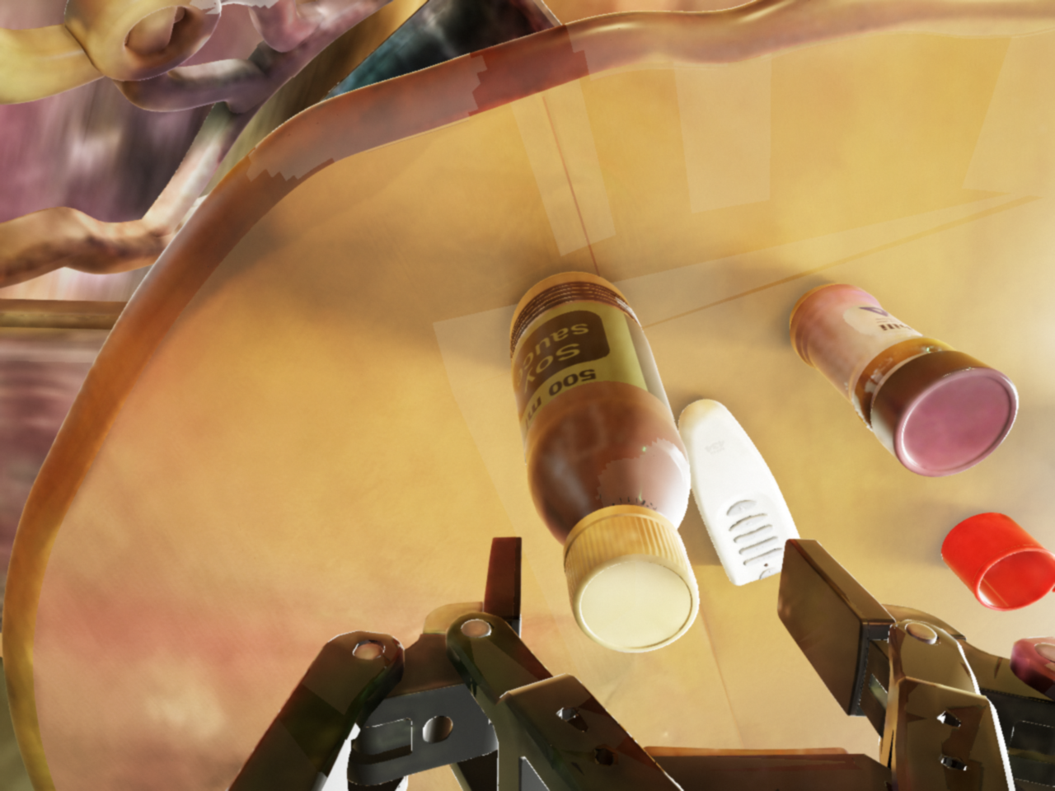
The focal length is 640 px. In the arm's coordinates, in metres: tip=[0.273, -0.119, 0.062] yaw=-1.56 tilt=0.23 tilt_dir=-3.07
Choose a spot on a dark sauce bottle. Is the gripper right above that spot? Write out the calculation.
Dark sauce bottle: pixel (615, 445)
Going straight down, the gripper lands at: (635, 532)
Gap right in the picture ≈ -0.003 m
Gap up in the picture ≈ 0.013 m
Picture right, in the arm's axes = (cos(yaw), sin(yaw)) = (cos(-1.56), sin(-1.56)) = (0.011, -1.000)
Picture up, in the arm's axes = (-sin(yaw), cos(yaw)) = (1.000, 0.011)
Move = gap right · picture right + gap up · picture up = -0.003 · (0.011, -1.000) + 0.013 · (1.000, 0.011) = (0.013, 0.003) m
New position = tip + move = (0.273, -0.119) + (0.013, 0.003) = (0.286, -0.116) m
Length of the move = √(0.013² + 0.003²) = 0.013 m
Lined up (within 0.02 m)? 0.013 < 0.02, so yes
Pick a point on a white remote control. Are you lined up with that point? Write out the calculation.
White remote control: pixel (735, 473)
Going straight down, the gripper lands at: (635, 532)
Gap right in the picture ≈ 0.094 m
Gap up in the picture ≈ -0.088 m, ignoring height (the point only appears above the landing spot because of the viewpoint)
Picture right, in the arm's axes = (cos(yaw), sin(yaw)) = (cos(-1.56), sin(-1.56)) = (0.011, -1.000)
Picture up, in the arm's axes = (-sin(yaw), cos(yaw)) = (1.000, 0.011)
Move = gap right · picture right + gap up · picture up = 0.094 · (0.011, -1.000) + (-0.088) · (1.000, 0.011) = (-0.087, -0.095) m
New position = tip + move = (0.273, -0.119) + (-0.087, -0.095) = (0.186, -0.214) m
Length of the move = √((-0.087)² + (-0.095)²) = 0.129 m
Lined up (within 0.02 m)? 0.129 ≥ 0.02, so no
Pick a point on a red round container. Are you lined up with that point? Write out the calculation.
Red round container: pixel (1005, 581)
Going straight down, the gripper lands at: (635, 532)
Gap right in the picture ≈ 0.287 m
Gap up in the picture ≈ -0.175 m
Picture right, in the arm's axes = (cos(yaw), sin(yaw)) = (cos(-1.56), sin(-1.56)) = (0.011, -1.000)
Picture up, in the arm's axes = (-sin(yaw), cos(yaw)) = (1.000, 0.011)
Move = gap right · picture right + gap up · picture up = 0.287 · (0.011, -1.000) + (-0.175) · (1.000, 0.011) = (-0.172, -0.289) m
New position = tip + move = (0.273, -0.119) + (-0.172, -0.289) = (0.101, -0.408) m
Length of the move = √((-0.172)² + (-0.289)²) = 0.336 m
Lined up (within 0.02 m)? 0.336 ≥ 0.02, so no
